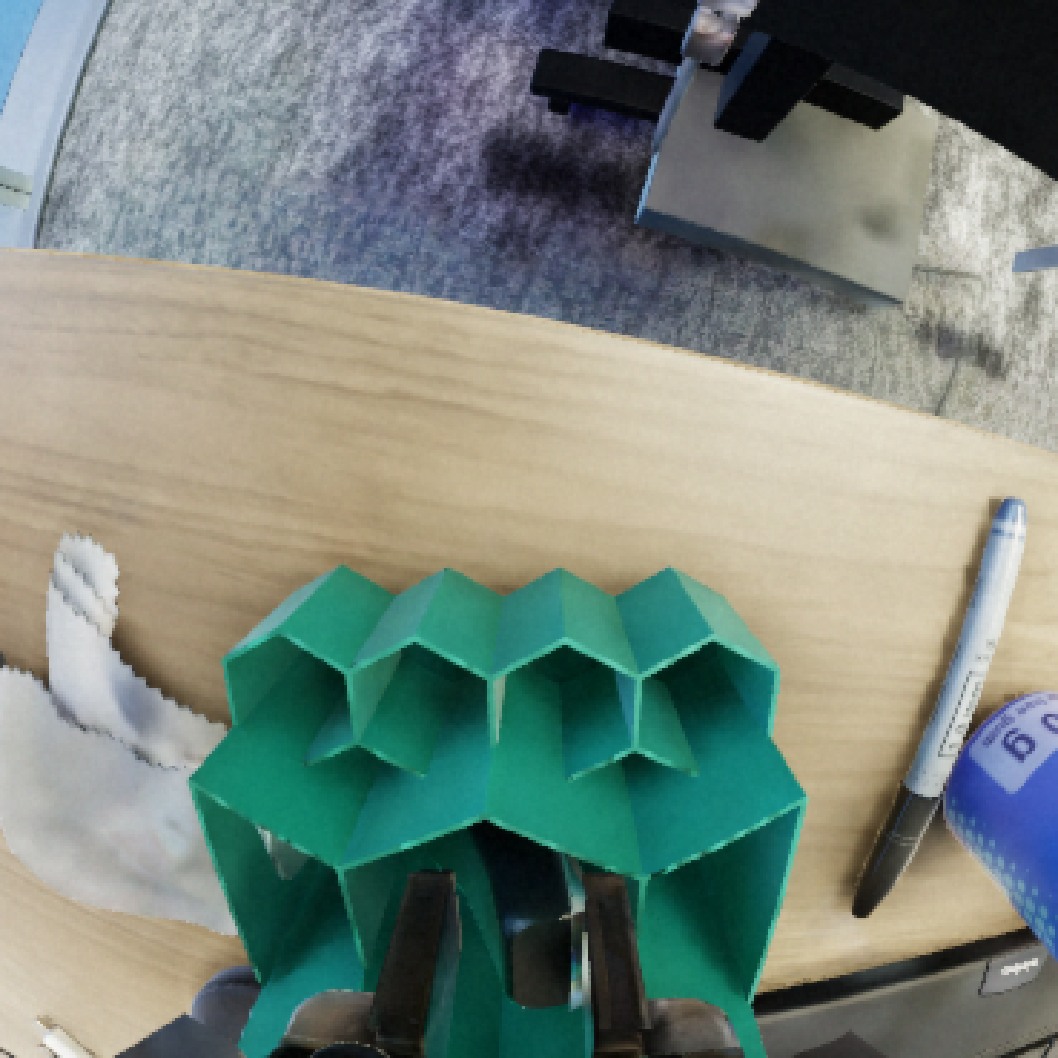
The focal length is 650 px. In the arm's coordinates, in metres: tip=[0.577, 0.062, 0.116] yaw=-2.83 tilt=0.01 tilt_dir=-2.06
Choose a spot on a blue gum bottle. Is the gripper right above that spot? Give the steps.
Blue gum bottle: pixel (1042, 821)
Where the gripper would land: (525, 807)
Offset right in the picture ≈ 0.126 m
Offset up in the picture ≈ -0.013 m
Picture right, in the arm's axes = (cos(yaw), sin(yaw)) = (cos(-2.83), sin(-2.83)) = (-0.952, -0.307)
Picture up, in the arm's axes = (-sin(yaw), cos(yaw)) = (0.307, -0.952)
Move = offset right · picture right + offset up · picture up = 0.126 · (-0.952, -0.307) + (-0.013) · (0.307, -0.952) = (-0.124, -0.026) m
Target = tip + move = (0.577, 0.062) + (-0.124, -0.026) = (0.453, 0.036) m
Distance to move = √((-0.124)² + (-0.026)²) = 0.127 m
Lined up (within 0.02 m)? 0.127 ≥ 0.02, so no
